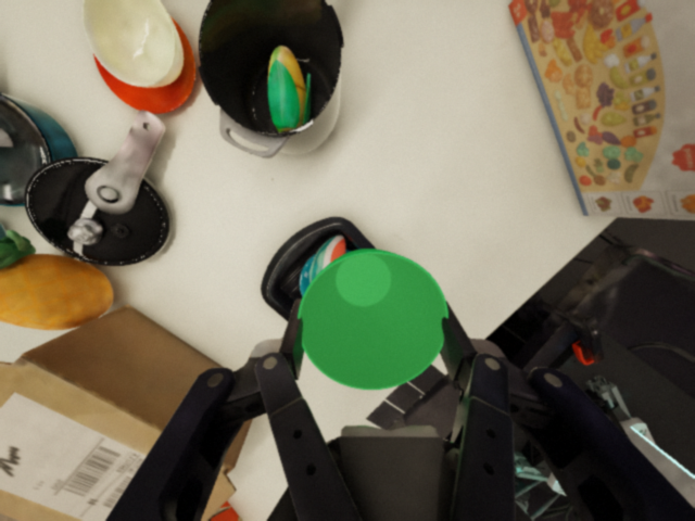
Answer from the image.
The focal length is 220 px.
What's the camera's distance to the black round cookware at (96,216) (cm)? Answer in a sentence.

It's roughly 24.1 centimetres from the lens.

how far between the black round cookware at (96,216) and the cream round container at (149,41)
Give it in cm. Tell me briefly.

Straight line: 19.4 centimetres.

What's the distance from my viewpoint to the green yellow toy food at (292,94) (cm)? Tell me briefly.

About 21.6 centimetres from the camera.

